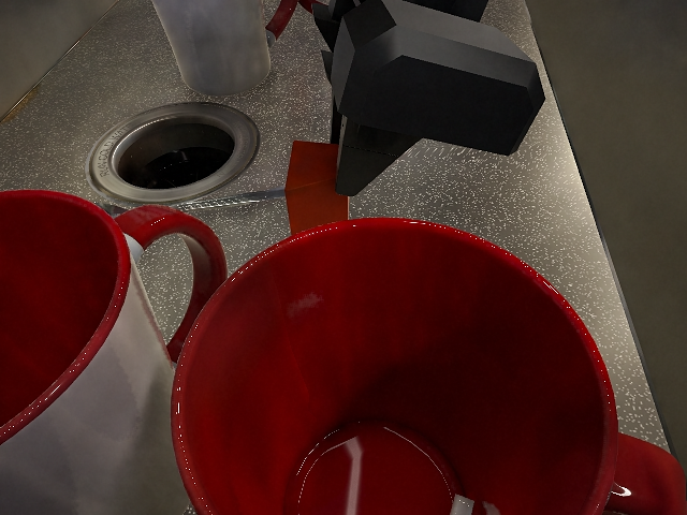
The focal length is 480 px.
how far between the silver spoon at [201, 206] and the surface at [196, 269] 4.2 inches.
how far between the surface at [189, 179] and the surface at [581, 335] 14.5 inches.
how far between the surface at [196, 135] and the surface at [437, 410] 12.3 inches.
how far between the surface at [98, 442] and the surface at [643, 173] 9.6 inches.
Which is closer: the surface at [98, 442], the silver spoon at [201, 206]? The surface at [98, 442].
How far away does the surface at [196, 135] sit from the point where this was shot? 15.6 inches.
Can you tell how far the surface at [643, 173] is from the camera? 9.0 inches.
